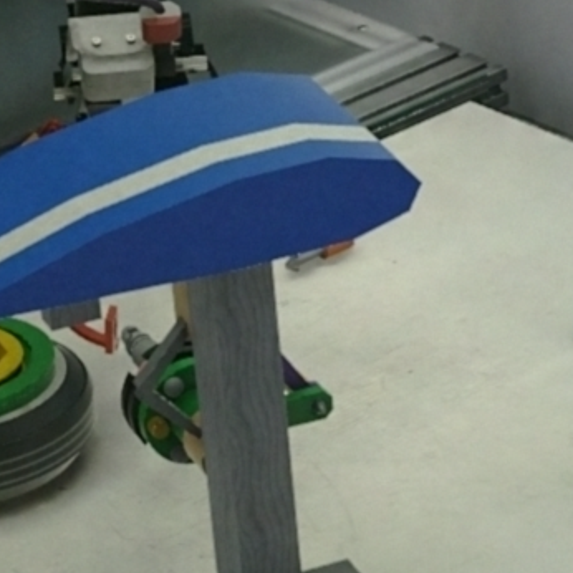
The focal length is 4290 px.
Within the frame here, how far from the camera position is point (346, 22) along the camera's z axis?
3.158 metres

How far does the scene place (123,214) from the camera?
2.106 meters

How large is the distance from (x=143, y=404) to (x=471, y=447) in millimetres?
297

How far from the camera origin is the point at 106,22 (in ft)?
8.212

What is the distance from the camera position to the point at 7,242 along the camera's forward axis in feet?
6.953

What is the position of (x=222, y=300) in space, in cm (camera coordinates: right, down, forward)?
(-3.3, 0.7, 222.4)

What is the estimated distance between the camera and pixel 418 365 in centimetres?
268.1

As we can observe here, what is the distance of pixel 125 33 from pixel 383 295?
350 millimetres

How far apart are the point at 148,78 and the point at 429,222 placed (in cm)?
41.8

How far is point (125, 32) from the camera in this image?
2.497 m

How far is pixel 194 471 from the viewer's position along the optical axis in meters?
2.585

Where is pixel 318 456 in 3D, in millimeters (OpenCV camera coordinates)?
(19, 102, 2589)

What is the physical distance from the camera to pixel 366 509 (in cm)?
252.8

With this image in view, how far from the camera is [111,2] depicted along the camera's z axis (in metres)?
2.566

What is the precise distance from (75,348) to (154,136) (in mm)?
587

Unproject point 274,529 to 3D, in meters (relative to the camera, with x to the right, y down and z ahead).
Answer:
(-0.007, 0.130, 2.293)
